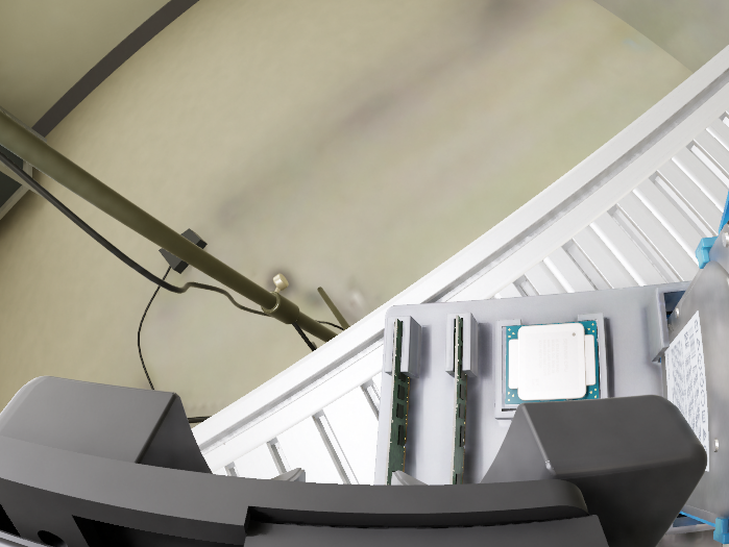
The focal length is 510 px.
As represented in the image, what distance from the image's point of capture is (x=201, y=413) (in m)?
1.25

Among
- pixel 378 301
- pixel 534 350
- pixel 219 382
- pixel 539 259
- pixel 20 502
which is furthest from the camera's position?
pixel 219 382

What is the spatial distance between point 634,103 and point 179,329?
134.8 cm

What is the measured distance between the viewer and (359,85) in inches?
57.25

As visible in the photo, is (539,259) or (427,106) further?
(427,106)

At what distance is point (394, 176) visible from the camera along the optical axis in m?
1.29

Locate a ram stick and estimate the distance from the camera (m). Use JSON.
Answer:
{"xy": [459, 417], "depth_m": 0.273}

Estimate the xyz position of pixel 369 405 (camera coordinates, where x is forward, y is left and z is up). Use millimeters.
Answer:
(324, -4, -85)

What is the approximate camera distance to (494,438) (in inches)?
11.14

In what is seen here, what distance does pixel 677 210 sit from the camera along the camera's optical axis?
0.29 metres

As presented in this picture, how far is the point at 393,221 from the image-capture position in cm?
124.7

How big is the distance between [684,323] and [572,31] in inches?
52.38

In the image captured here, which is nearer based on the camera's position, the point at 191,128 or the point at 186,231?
the point at 186,231

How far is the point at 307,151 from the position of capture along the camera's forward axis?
4.705 ft

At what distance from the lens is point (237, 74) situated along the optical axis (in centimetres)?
169.9

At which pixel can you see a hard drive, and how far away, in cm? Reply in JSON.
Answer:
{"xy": [715, 366], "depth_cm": 15.3}

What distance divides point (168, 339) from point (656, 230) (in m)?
1.33

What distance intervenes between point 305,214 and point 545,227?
1067 mm

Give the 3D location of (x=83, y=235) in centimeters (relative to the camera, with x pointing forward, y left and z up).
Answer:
(171.1, 104.0, 12.9)
